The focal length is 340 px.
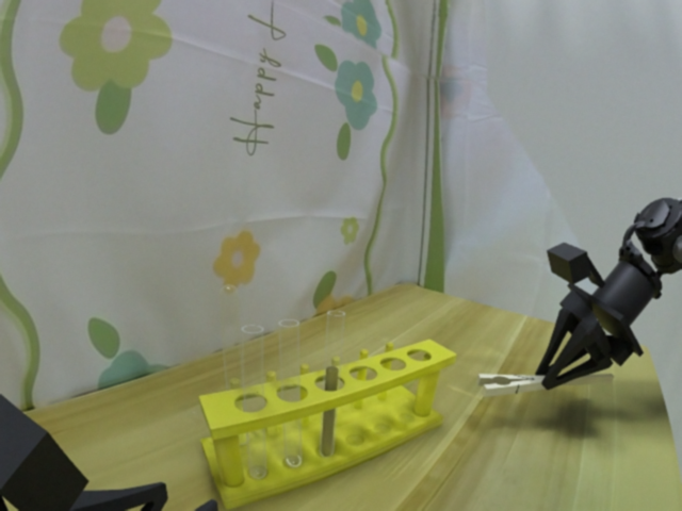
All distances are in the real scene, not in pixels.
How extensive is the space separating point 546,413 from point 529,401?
30 mm

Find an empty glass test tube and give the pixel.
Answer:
(233, 346)

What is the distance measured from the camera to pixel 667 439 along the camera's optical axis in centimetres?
23.3

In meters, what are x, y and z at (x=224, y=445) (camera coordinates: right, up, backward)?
(-0.081, -0.133, -0.203)

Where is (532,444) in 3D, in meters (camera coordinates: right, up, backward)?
(0.201, -0.199, -0.281)

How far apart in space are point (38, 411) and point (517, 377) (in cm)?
52.1

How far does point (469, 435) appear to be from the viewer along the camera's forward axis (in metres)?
0.305

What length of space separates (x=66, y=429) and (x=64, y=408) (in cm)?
3.9

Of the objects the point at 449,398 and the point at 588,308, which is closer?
the point at 588,308

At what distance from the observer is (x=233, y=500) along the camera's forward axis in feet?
0.669

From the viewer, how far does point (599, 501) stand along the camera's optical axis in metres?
0.187

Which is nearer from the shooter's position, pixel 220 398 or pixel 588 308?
pixel 220 398

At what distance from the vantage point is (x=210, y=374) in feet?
1.270

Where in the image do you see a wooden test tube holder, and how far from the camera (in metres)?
(496, 380), 0.314 metres

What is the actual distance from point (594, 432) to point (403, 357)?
0.860ft

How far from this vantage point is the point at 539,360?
17.99 inches

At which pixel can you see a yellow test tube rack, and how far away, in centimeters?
[392, 411], 33.1 centimeters

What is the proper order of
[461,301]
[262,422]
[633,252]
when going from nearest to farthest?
[262,422]
[633,252]
[461,301]

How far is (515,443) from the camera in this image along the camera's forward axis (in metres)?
0.286

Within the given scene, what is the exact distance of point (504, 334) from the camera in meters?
0.550
